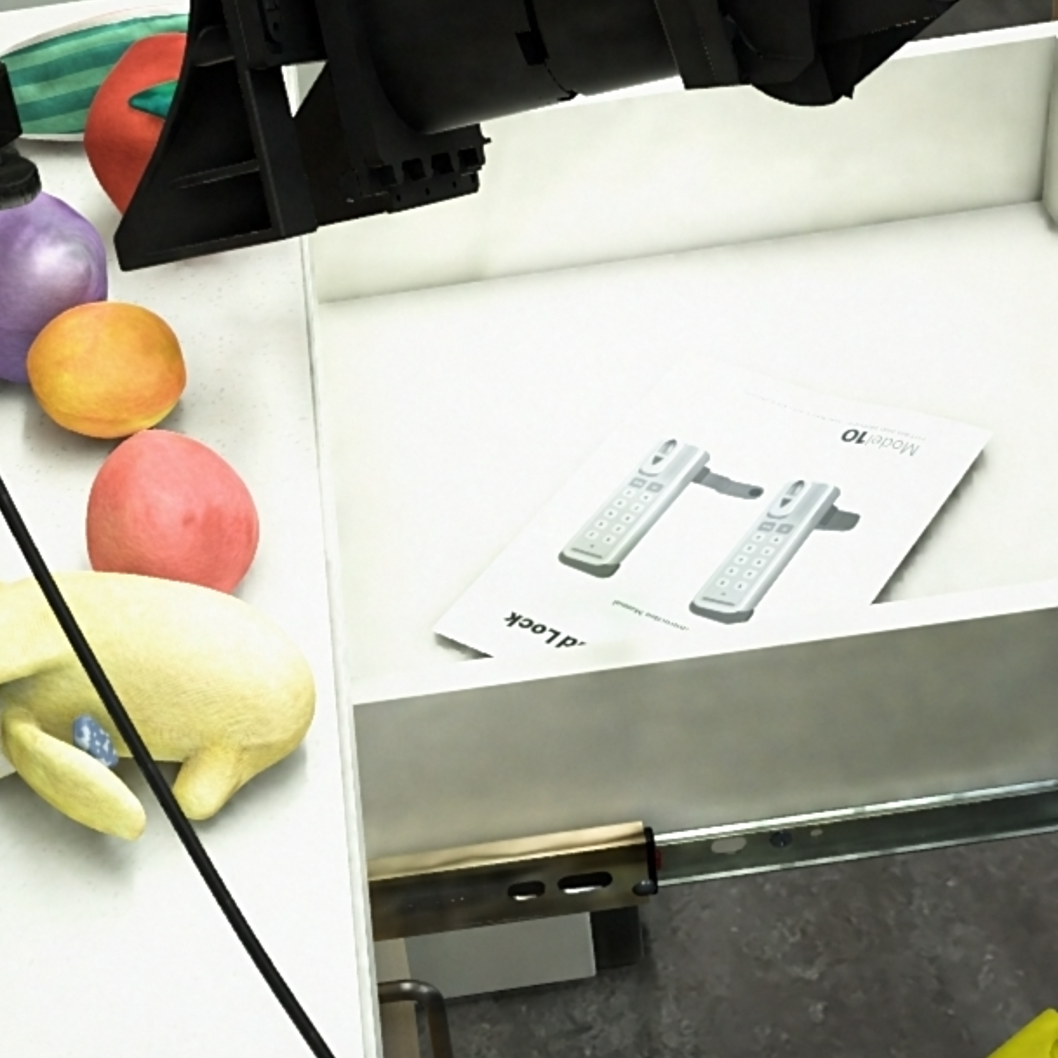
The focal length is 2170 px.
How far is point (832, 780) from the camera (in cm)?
77.2
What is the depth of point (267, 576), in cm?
68.4
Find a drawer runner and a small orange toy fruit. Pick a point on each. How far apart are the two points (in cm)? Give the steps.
Drawer runner: at (606, 884), depth: about 78.0 cm
Small orange toy fruit: at (89, 348), depth: about 72.6 cm
Gap across the image: about 26.1 cm
Depth gap = 78.0 - 72.6 = 5.4 cm
Distance = sqrt(gap across the image^2 + depth gap^2) = sqrt(26.1^2 + 5.4^2) = 26.7 cm
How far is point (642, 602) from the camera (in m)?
0.883
